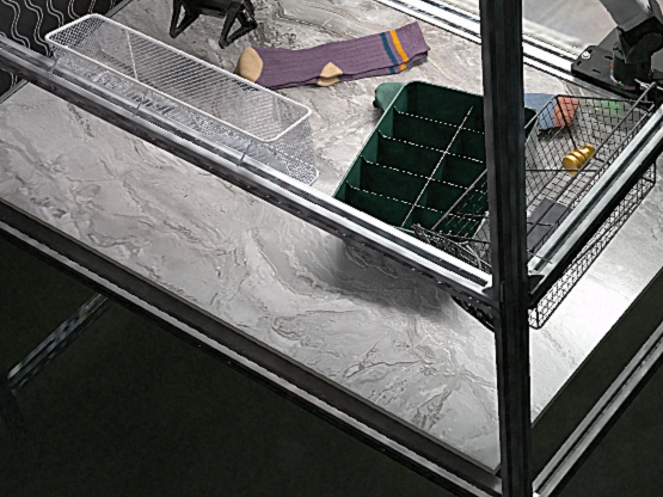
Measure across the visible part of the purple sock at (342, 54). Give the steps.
Real span ≈ 32.1 cm
Endpoints: (236, 70), (425, 42)
Span in pixels = √((425 - 236)² + (70 - 42)²) = 191 px
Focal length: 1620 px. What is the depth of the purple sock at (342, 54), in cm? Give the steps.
Distance from the camera = focal length · real span / span in pixels = 1620 · 32.1 / 191 = 272.3 cm
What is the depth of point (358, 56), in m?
2.74
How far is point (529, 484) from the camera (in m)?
2.12
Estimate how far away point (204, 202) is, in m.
2.53
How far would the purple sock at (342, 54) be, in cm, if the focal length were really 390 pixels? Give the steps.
Distance from the camera = focal length · real span / span in pixels = 390 · 32.1 / 191 = 65.5 cm
